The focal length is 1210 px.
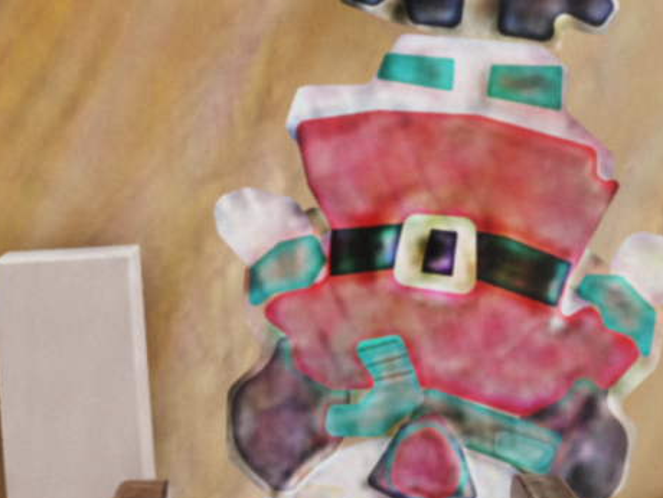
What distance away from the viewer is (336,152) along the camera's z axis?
22.1 cm

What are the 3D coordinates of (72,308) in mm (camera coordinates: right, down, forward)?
(-45, 10, 207)

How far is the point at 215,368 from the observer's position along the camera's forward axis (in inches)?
8.87

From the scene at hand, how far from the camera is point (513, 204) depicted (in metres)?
0.223

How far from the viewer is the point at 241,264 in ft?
0.731

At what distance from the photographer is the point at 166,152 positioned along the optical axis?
220 mm

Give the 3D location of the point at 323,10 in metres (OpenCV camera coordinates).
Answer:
(-0.001, -0.043, 0.218)

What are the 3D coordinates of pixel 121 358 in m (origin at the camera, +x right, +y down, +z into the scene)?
(-0.036, 0.019, 0.209)

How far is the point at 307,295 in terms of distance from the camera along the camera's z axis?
22.4 cm

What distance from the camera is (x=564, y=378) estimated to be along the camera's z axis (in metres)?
0.228

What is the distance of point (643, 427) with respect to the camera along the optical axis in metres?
0.230

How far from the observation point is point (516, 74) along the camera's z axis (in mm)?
220

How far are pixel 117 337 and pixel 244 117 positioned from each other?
46 millimetres
